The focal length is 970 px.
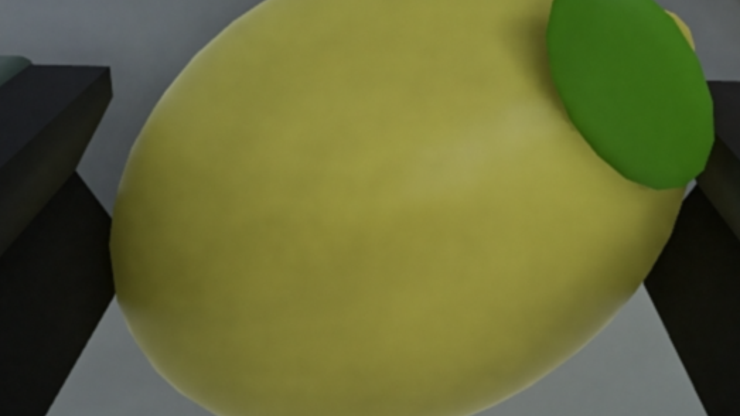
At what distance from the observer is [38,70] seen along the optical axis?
3.64 inches

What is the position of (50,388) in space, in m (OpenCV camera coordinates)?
(-0.026, 0.014, 0.079)

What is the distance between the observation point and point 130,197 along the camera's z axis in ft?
0.282

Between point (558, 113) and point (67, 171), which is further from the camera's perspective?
point (67, 171)

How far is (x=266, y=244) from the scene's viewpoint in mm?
76

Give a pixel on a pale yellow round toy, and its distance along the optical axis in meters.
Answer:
(372, 273), 0.074 meters

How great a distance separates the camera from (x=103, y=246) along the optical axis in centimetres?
9.6

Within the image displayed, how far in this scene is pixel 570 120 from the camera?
2.82 inches

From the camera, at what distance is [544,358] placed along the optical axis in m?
0.083

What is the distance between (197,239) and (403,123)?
0.020 metres

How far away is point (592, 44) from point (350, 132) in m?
0.019

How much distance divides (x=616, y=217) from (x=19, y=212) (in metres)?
0.047

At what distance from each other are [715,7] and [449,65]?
6.2 cm

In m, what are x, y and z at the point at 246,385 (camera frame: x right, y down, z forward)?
(-0.011, 0.015, 0.084)

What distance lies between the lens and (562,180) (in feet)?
0.238

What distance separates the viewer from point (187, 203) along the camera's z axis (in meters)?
0.079
